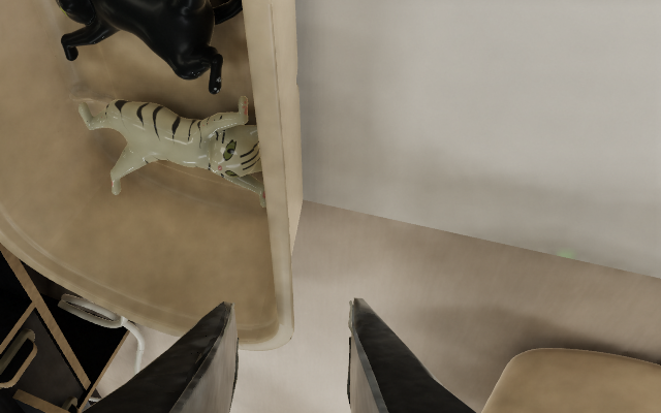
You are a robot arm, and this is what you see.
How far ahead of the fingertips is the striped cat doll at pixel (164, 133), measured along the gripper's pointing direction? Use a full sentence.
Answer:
Moving straight along its axis, the tool tip reaches the level of the striped cat doll at pixel (164, 133) after 0.078 m.
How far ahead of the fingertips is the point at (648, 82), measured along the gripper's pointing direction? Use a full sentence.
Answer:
Moving straight along its axis, the tool tip reaches the level of the point at (648, 82) after 0.036 m.
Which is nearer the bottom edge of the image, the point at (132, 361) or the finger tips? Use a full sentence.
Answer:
The point at (132, 361) is closer to the bottom edge than the finger tips.
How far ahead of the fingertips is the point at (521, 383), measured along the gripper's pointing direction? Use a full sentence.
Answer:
Moving straight along its axis, the tool tip reaches the level of the point at (521, 383) after 0.063 m.
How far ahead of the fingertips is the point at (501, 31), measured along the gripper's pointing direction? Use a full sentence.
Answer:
Moving straight along its axis, the tool tip reaches the level of the point at (501, 31) after 0.046 m.
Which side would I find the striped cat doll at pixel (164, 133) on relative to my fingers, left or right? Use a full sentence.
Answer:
To center on the striped cat doll at pixel (164, 133), the arm must translate left.
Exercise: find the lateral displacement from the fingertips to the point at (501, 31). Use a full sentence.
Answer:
Measured left/right from the fingertips, the point at (501, 31) sits 0.047 m to the right.
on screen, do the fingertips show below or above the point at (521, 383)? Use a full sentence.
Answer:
In the 2D image, the fingertips are above the point at (521, 383).
